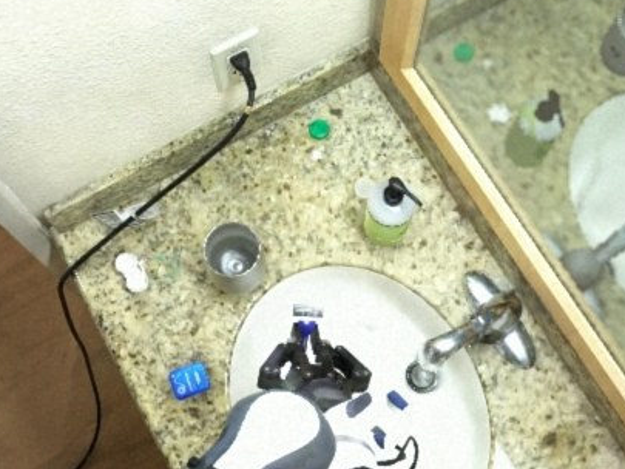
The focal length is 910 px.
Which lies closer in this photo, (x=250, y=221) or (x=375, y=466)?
(x=375, y=466)

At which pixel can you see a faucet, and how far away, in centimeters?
[499, 315], 118.5 centimeters

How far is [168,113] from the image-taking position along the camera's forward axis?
1.26 m

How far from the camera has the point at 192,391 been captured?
1283 mm

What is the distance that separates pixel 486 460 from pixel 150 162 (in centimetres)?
65.0

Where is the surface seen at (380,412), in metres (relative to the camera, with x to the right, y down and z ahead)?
(0.068, 0.179, 0.929)

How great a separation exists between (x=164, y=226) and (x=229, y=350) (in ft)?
0.70

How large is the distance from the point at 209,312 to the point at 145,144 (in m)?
0.26

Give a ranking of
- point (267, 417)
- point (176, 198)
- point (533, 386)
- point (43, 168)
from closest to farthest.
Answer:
1. point (267, 417)
2. point (43, 168)
3. point (533, 386)
4. point (176, 198)

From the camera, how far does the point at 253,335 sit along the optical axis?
1.40 meters

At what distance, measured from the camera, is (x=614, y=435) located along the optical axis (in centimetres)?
126.4

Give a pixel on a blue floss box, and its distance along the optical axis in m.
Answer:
[196,383], 1.286 m

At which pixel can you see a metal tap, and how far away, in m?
(482, 286), 1.323 m

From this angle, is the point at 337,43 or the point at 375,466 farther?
the point at 337,43

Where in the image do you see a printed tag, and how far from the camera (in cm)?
(130, 215), 131.4 cm

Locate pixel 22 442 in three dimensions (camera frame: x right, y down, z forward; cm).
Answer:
(-65.9, 47.1, 209.5)

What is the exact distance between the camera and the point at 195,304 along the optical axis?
1.34m

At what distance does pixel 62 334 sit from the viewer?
2.17m

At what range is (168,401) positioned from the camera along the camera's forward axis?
1.29 meters

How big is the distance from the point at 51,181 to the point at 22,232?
0.11 metres

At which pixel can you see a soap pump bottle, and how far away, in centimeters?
(381, 224), 126.3 centimeters

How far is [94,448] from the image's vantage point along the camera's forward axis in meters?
2.09

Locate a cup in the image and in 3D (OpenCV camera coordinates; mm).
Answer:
(233,273), at (-114, 57, 1327)
